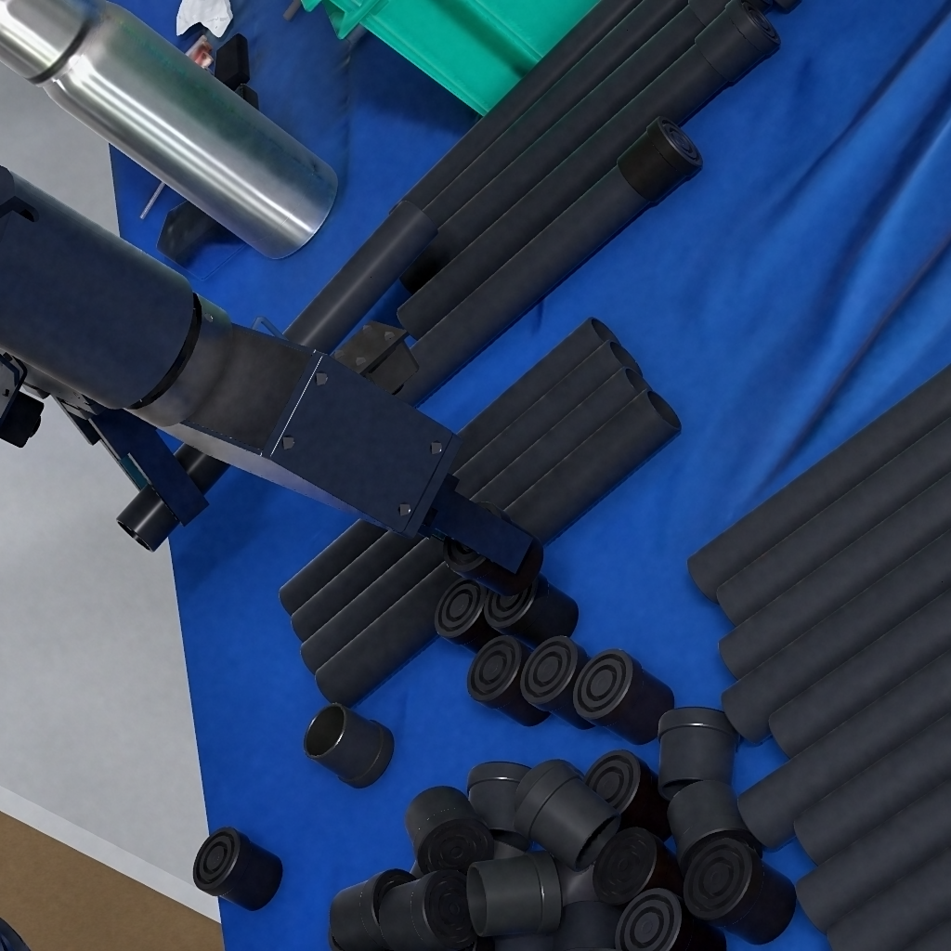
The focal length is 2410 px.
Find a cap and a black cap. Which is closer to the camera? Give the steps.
Cap: pixel (654, 164), depth ≈ 118.5 cm
Black cap: pixel (760, 891), depth ≈ 89.1 cm
Depths: 89.1 < 118.5
Closer: black cap
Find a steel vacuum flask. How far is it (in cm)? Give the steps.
Location: (138, 95)
Edge pixels: (84, 51), (320, 225)
Span in pixels = sqrt((320 - 84)^2 + (225 - 51)^2) = 293 px
True span ≈ 17.9 cm
Distance = focal length * true span / span in pixels = 2410 * 17.9 / 293 = 147.2 cm
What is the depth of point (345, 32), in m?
1.28
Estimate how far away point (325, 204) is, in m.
1.45
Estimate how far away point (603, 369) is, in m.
1.13
